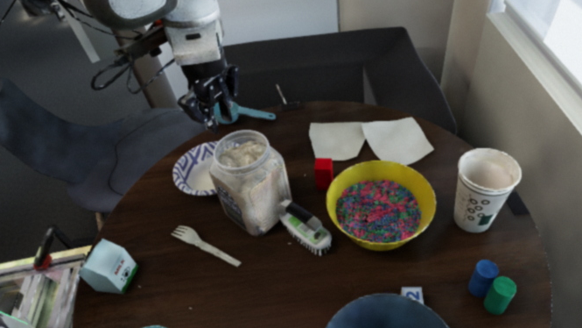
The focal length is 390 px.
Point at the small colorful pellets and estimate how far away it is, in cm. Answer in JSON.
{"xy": [354, 226], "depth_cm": 62.2}
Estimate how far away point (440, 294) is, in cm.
57.6
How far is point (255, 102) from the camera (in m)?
1.817
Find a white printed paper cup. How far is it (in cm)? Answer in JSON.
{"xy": [480, 188], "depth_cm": 55.1}
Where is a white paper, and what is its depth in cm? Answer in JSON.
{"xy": [395, 134], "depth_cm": 82.5}
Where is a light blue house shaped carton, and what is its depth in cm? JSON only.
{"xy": [117, 269], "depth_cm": 59.7}
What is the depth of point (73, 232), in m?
2.100
